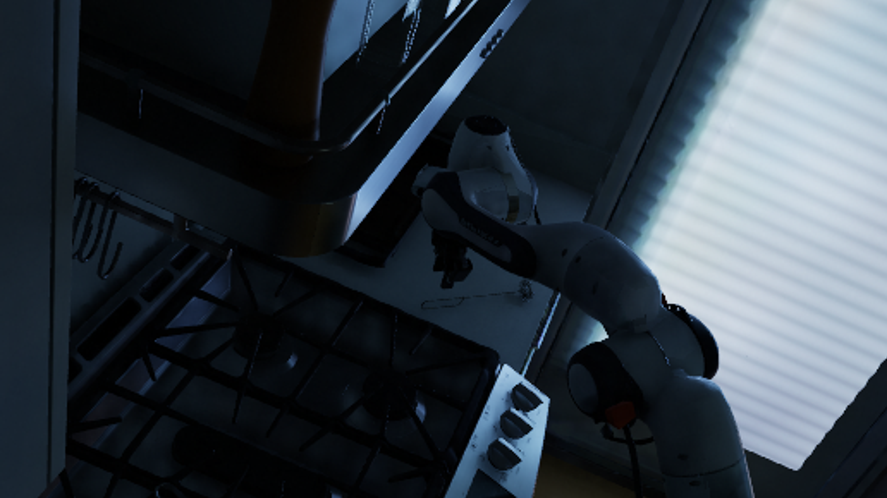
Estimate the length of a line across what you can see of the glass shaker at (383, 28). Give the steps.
Physical size ≈ 4.0 cm
Edge pixels: (364, 23), (413, 38)
Size in the image = sqrt((413 - 364)^2 + (38 - 23)^2) = 51 px
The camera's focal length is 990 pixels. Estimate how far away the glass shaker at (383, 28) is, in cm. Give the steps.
Depth = focal length * physical size / size in the image = 990 * 4.0 / 51 = 77.6 cm
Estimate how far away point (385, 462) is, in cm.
158.3
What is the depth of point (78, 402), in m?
1.389
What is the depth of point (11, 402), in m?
0.673
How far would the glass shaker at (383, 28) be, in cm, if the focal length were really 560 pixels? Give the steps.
Depth = focal length * physical size / size in the image = 560 * 4.0 / 51 = 43.9 cm
